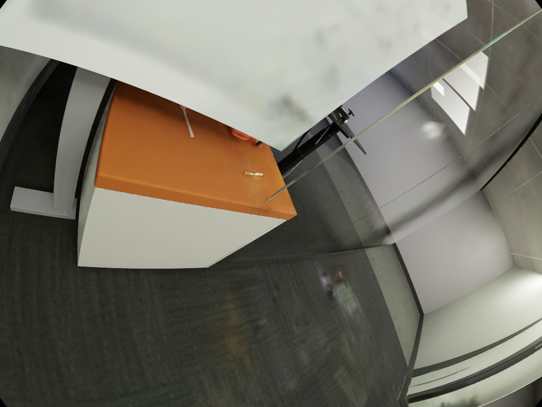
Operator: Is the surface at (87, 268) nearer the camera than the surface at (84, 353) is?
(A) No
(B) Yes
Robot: A
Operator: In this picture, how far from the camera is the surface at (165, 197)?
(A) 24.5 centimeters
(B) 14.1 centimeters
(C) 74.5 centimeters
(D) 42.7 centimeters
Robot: D
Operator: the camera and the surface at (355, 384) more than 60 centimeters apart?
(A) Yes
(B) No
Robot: A
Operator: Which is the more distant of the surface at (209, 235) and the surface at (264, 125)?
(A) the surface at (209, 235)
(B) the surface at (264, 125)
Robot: A
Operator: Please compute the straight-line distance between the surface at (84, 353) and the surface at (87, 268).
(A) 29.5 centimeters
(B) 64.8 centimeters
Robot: A
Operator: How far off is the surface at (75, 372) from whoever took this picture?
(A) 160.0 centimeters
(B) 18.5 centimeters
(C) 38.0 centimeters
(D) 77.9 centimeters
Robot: C
